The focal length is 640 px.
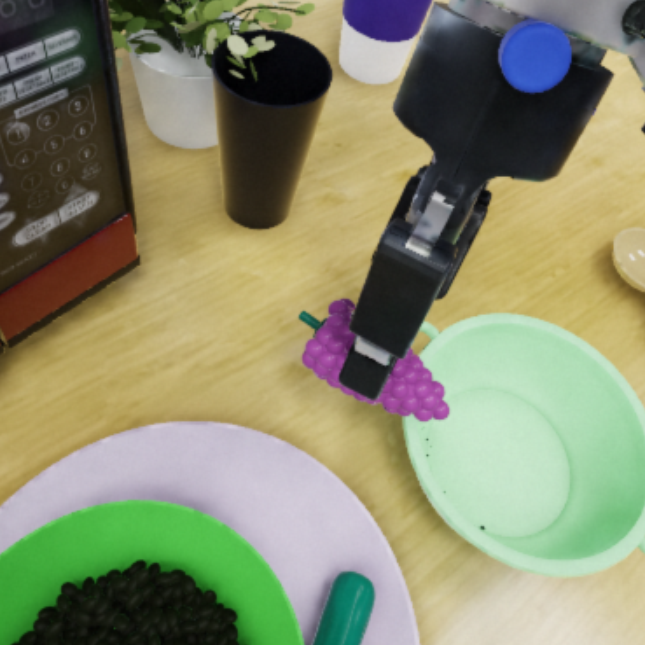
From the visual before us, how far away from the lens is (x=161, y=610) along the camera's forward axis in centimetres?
32.6

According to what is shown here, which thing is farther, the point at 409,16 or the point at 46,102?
the point at 409,16

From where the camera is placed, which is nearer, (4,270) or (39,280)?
(4,270)

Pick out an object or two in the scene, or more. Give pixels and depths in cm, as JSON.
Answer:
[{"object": "purple grapes", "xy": [423, 392], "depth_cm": 31.3}, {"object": "green plant", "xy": [168, 27], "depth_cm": 45.0}, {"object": "light green container", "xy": [582, 467], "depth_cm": 42.5}, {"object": "black cup", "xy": [264, 177], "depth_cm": 43.1}]

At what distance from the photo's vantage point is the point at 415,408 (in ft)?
1.03

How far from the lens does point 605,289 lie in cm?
51.7

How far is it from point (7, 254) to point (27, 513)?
140mm

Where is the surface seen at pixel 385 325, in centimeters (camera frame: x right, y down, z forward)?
(2.5, 0.1, 25.2)

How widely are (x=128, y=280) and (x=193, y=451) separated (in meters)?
0.14

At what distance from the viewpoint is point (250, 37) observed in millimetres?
407

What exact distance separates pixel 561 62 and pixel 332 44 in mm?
485

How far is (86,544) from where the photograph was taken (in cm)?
32.3

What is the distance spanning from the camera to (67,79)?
0.915 feet

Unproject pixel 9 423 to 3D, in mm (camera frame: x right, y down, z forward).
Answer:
(-186, 59, 392)

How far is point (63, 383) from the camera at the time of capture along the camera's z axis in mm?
409

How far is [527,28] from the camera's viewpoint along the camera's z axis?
7.48 inches

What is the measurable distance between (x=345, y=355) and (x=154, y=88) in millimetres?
284
